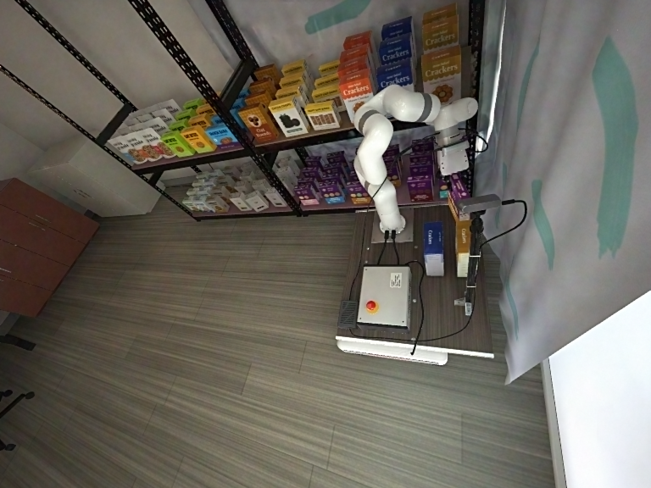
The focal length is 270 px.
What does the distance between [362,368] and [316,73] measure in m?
1.73

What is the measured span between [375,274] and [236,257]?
4.741 ft

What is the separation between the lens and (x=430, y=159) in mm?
1725

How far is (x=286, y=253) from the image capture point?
210.1cm

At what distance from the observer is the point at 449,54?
3.396 ft

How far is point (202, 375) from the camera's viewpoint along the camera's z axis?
1.84 meters

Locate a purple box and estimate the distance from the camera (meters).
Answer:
[424,193], 1.703 meters

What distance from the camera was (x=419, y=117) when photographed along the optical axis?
0.93 meters

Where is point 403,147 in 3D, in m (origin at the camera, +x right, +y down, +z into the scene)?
(0.567, -0.696, 1.987)

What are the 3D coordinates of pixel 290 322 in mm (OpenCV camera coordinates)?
(-229, 510, 1789)

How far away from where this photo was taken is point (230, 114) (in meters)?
1.48

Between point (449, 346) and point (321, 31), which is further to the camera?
point (321, 31)

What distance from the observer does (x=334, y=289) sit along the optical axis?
1.79m

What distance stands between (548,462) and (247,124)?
2.05m

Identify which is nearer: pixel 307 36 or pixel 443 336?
pixel 443 336

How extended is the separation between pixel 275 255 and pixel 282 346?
696 mm

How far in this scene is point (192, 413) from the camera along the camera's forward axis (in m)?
1.72

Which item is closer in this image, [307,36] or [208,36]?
[307,36]
